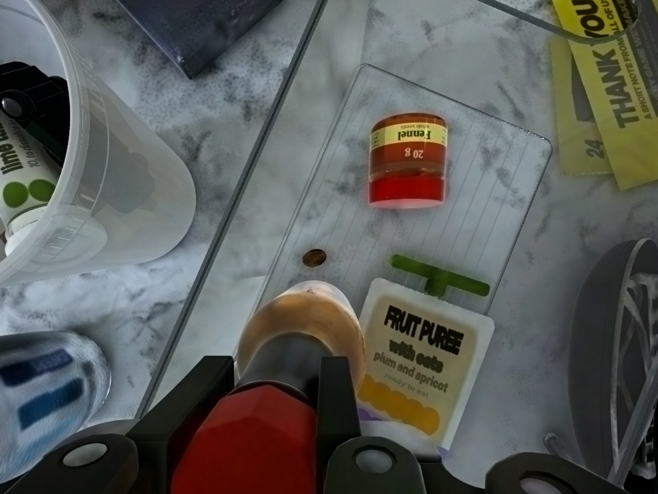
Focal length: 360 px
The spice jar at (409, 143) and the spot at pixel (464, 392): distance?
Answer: I'd say 15.0 centimetres.
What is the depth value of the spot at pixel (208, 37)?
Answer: Roughly 22.8 centimetres from the viewpoint.
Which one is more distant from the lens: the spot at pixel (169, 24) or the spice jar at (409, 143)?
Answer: That would be the spot at pixel (169, 24).
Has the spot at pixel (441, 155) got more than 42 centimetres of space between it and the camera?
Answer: No
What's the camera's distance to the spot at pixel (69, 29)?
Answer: Depth: 25.1 centimetres.
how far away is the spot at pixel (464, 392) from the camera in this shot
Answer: Approximately 21.6 centimetres.
